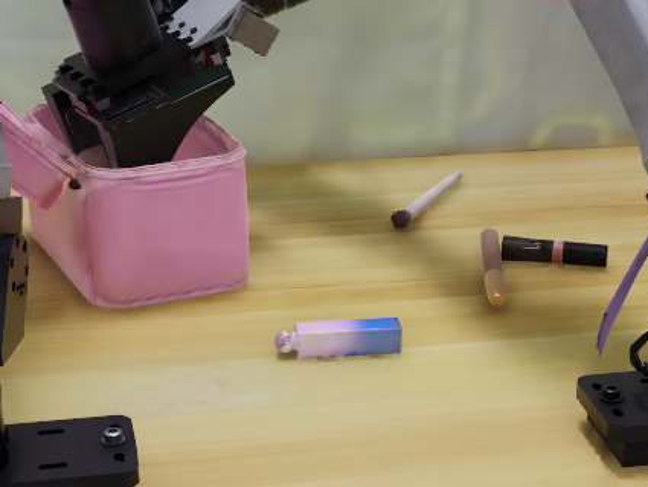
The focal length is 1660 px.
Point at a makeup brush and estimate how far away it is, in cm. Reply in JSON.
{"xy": [430, 194], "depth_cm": 135.5}
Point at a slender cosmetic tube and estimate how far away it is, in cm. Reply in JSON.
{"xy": [491, 274], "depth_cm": 118.3}
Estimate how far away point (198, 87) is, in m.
1.148
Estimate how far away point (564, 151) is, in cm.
150.3
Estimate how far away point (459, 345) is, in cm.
109.9
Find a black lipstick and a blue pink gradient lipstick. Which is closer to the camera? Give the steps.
Black lipstick: pixel (583, 258), depth ≈ 122.7 cm
Blue pink gradient lipstick: pixel (372, 342), depth ≈ 108.0 cm
Depths: 108.0 < 122.7
Closer: blue pink gradient lipstick
